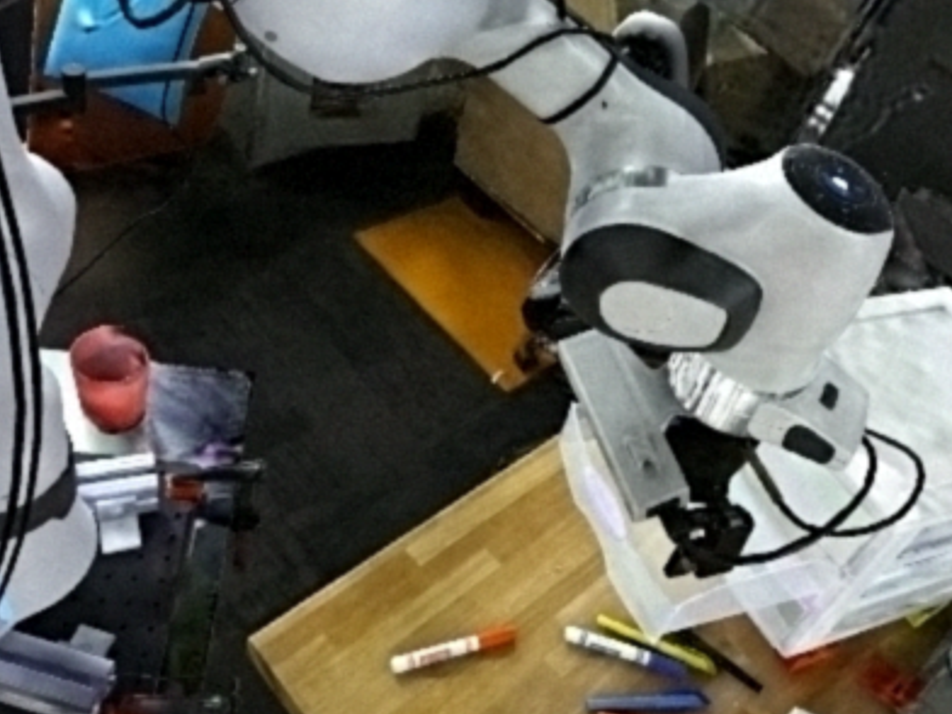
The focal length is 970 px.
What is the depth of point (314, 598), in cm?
102.7
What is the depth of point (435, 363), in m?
2.34
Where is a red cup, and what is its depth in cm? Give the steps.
Pixel: (122, 387)
Endpoints: (109, 326), (109, 434)
Size in pixels = 434 - 326 = 108 px
Real size ≈ 12.0 cm
Depth = focal length * real size / size in pixels = 970 * 12.0 / 108 = 107.8 cm
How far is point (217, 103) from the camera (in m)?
2.47
